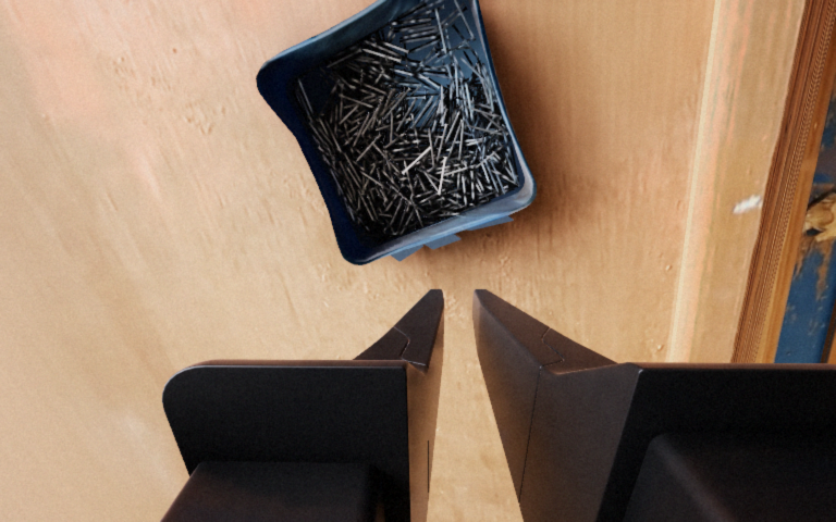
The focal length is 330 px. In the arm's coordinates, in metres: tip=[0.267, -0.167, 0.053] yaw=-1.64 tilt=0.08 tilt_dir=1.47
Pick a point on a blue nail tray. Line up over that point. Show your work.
Blue nail tray: pixel (281, 98)
Spot straight below the gripper: (455, 226)
Offset right in the image ≈ -0.092 m
Offset up in the image ≈ 0.071 m
Image right, in the arm's axes = (cos(yaw), sin(yaw)) = (cos(-1.64), sin(-1.64)) = (-0.069, -0.998)
Image up, in the arm's axes = (-sin(yaw), cos(yaw)) = (0.998, -0.069)
Move = offset right × image right + offset up × image up = -0.092 × (-0.069, -0.998) + 0.071 × (0.998, -0.069) = (0.077, 0.087) m
New position = tip + move = (0.267, -0.167) + (0.077, 0.087) = (0.344, -0.080) m
Distance to move = √(0.077² + 0.087²) = 0.116 m
Lined up already (within 0.02 m)? 0.116 ≥ 0.02, so no
